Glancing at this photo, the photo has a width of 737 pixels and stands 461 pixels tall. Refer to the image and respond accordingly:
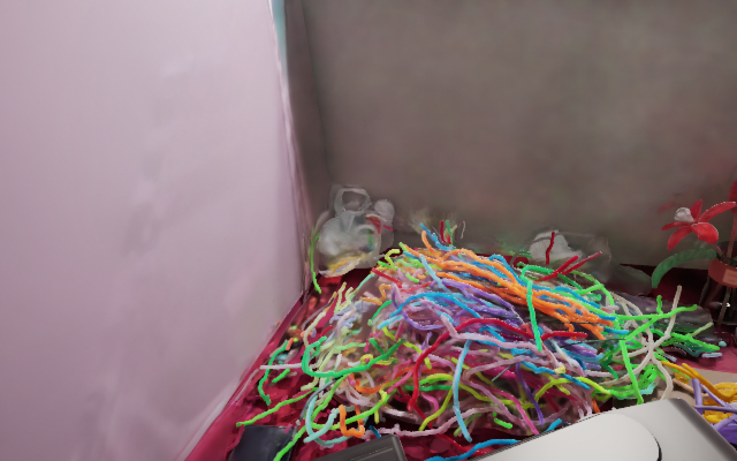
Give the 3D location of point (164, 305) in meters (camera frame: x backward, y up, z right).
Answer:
(-0.527, -0.089, -0.242)

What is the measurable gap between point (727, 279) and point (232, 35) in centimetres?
77.0

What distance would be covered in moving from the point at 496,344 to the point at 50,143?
0.496 metres

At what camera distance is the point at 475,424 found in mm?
557

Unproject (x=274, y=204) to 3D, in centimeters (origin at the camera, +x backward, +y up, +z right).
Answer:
(-73.5, 4.3, -15.5)

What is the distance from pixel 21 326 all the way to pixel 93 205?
123mm

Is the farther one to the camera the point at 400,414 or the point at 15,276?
the point at 400,414

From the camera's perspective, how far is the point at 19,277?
1.231ft

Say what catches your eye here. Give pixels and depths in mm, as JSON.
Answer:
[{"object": "plastic bag", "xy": [352, 247], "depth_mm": 832}, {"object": "orange strand", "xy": [357, 435], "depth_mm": 509}, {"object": "artificial flowers", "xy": [688, 216], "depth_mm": 611}, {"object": "light blue strand", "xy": [462, 356], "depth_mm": 519}]

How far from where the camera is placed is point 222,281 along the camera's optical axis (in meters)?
0.625

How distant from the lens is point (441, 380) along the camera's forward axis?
566mm

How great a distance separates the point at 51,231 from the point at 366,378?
39.9cm

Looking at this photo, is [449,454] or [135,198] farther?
[449,454]

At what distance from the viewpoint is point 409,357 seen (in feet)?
1.939

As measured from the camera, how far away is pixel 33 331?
39.0 centimetres

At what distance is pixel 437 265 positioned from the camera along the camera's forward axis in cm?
66.2

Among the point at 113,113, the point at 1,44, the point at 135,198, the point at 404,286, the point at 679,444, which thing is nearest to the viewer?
the point at 679,444

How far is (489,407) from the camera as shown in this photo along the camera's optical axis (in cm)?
53.3
